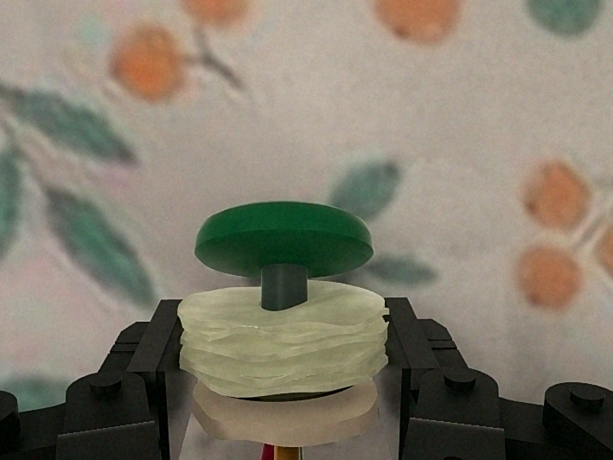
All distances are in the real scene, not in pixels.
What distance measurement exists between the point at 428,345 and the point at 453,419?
0.090ft

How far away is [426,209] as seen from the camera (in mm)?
207

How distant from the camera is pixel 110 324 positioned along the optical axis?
20.8 cm

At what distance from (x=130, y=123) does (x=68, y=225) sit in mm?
35

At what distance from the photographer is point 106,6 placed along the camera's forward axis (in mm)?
207

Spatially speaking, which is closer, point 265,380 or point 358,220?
point 265,380

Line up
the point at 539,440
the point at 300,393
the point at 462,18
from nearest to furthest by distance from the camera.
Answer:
the point at 539,440 → the point at 300,393 → the point at 462,18

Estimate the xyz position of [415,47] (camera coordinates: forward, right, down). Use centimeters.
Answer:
(20.7, 3.1, -5.3)

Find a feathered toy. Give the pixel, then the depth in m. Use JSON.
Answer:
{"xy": [271, 367], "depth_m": 0.126}

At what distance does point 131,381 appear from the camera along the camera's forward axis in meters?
0.114

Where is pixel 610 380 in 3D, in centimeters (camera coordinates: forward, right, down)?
(20.7, 8.8, 4.3)

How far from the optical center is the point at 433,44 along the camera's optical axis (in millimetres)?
207

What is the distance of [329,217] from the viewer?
5.37 inches

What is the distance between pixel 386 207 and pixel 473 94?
0.041 metres

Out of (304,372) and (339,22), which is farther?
(339,22)

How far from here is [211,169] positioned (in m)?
0.207

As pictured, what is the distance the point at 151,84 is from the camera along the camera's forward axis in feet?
0.681

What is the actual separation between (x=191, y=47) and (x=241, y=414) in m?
0.118
